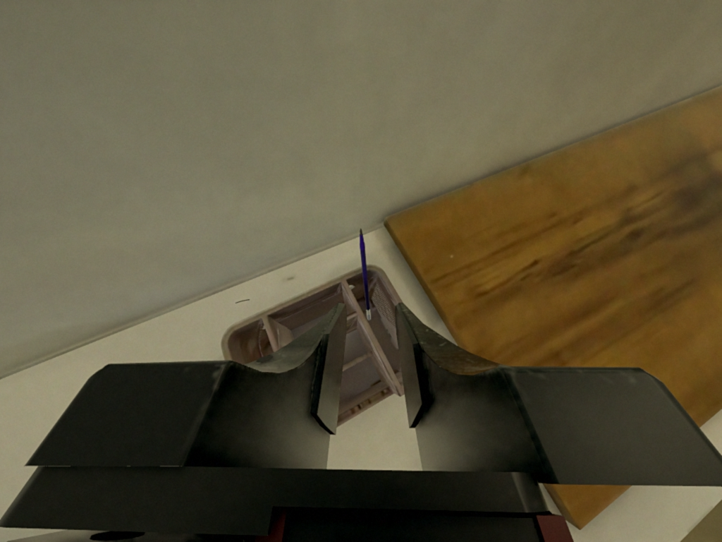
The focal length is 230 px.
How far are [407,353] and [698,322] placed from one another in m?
0.408

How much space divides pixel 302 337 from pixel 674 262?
1.554 feet

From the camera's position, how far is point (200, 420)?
2.9 cm

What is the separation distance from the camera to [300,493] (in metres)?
0.024

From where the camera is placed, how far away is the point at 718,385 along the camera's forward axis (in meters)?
0.242

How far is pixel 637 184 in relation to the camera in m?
0.343

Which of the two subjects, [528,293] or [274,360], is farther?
[528,293]

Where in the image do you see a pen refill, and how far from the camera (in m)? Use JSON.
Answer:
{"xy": [364, 271], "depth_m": 0.193}

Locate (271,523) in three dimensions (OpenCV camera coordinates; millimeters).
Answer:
(-9, 26, 23)

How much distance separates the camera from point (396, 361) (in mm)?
246

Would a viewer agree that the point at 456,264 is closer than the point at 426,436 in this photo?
No

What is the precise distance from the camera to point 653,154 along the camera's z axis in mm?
369

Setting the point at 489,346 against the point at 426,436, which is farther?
the point at 489,346

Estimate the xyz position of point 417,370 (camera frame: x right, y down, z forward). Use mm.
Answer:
(20, 35, 80)

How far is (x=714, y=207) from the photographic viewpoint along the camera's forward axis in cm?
33.3

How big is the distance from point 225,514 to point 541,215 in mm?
400

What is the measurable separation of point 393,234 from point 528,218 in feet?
0.608

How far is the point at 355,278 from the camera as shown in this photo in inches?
8.03
